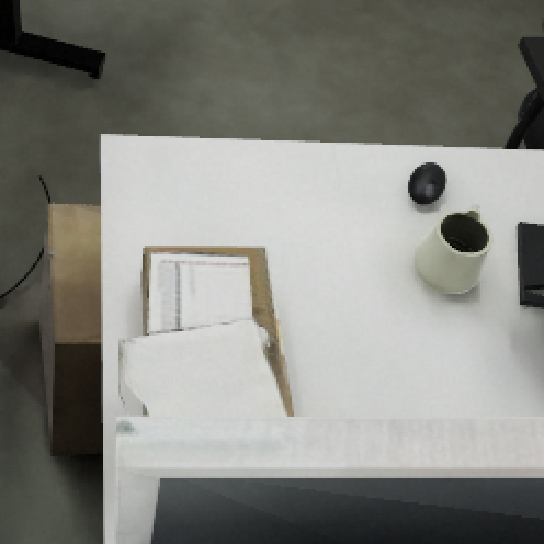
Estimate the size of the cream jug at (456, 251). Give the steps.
Actual size ≈ 12.3 cm
Opposite edges: (429, 285), (482, 221)
Size in the image = sqrt((482 - 429)^2 + (285 - 221)^2) = 83 px
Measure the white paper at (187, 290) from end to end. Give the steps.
Actual size ≈ 13.8 cm
Opposite edges: (149, 290), (249, 290)
Size in the image = 249 - 149 = 100 px
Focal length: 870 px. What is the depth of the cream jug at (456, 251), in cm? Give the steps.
Depth = focal length * actual size / size in the image = 870 * 12.3 / 83 = 128.9 cm
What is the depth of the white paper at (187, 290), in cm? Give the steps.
Depth = focal length * actual size / size in the image = 870 * 13.8 / 100 = 120.1 cm
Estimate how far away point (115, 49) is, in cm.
270.5
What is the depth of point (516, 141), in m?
1.893
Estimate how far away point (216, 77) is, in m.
2.661
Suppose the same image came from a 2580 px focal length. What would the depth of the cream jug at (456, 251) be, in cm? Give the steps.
Depth = focal length * actual size / size in the image = 2580 * 12.3 / 83 = 382.3 cm
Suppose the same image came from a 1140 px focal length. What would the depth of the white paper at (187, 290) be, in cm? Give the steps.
Depth = focal length * actual size / size in the image = 1140 * 13.8 / 100 = 157.3 cm
